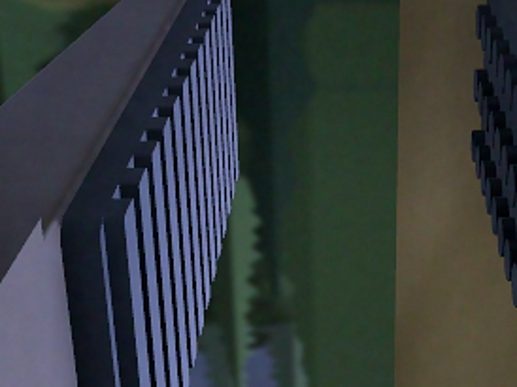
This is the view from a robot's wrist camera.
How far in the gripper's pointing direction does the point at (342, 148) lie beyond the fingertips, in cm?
0.7

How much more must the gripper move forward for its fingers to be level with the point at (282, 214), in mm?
7

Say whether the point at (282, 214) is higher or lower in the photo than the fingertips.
lower

